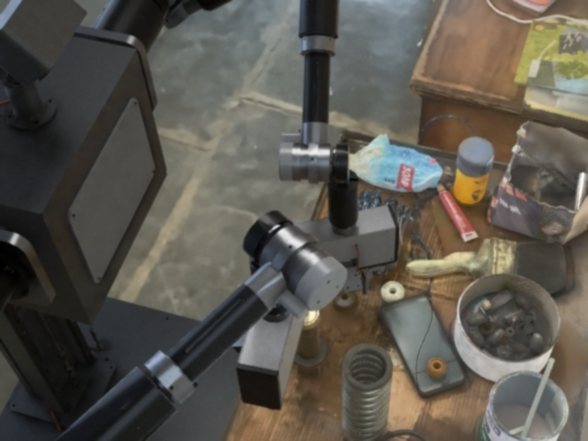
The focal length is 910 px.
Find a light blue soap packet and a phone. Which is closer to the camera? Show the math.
Light blue soap packet: pixel (421, 167), depth: about 154.3 cm
Phone: pixel (424, 334), depth: about 139.0 cm
Compare the depths: 139.0 < 154.3
Answer: phone
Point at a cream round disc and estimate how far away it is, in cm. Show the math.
Position in the image: (401, 289)
Edges: (381, 291), (404, 291)
Size in pixels = 404 - 381 = 23 px
Actual size: about 3.5 cm
Depth = focal length * actual size / size in pixels = 910 * 3.5 / 23 = 138.5 cm
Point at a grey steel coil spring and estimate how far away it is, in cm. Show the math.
Position in the image: (361, 367)
Edges: (342, 392), (390, 392)
Size in pixels = 390 - 342 = 48 px
Actual size: about 6.6 cm
Depth = focal length * actual size / size in pixels = 910 * 6.6 / 48 = 125.1 cm
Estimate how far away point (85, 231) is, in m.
1.241
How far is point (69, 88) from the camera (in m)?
1.238
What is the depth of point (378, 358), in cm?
119.5
